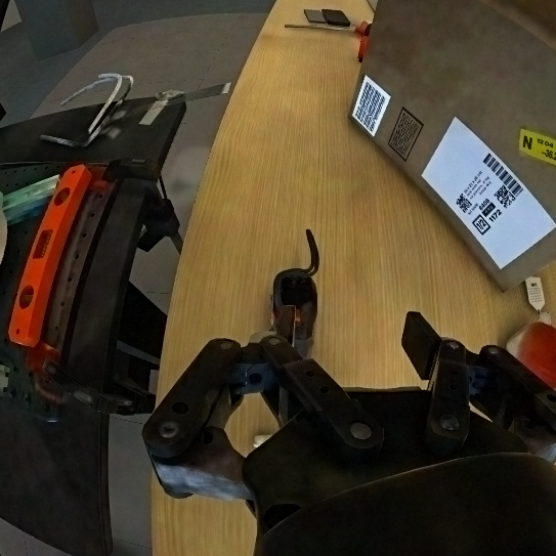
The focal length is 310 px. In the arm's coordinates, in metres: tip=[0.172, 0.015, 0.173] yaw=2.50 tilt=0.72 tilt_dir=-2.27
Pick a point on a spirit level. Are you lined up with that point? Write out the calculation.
Spirit level: at (66, 196)
Where the gripper would land if lowered straight down: (319, 354)
Offset right in the picture ≈ -0.288 m
Offset up in the picture ≈ 0.126 m
Picture right, in the arm's axes = (cos(yaw), sin(yaw)) = (cos(2.50), sin(2.50)) = (-0.801, 0.598)
Picture up, in the arm's axes = (-sin(yaw), cos(yaw)) = (-0.598, -0.801)
Move = offset right × picture right + offset up × picture up = -0.288 × (-0.801, 0.598) + 0.126 × (-0.598, -0.801) = (0.155, -0.273) m
Target = tip + move = (0.172, 0.015) + (0.155, -0.273) = (0.327, -0.258) m
Length of the move = √(0.155² + (-0.273)²) = 0.314 m
Lined up (within 0.02 m)? 0.314 ≥ 0.02, so no
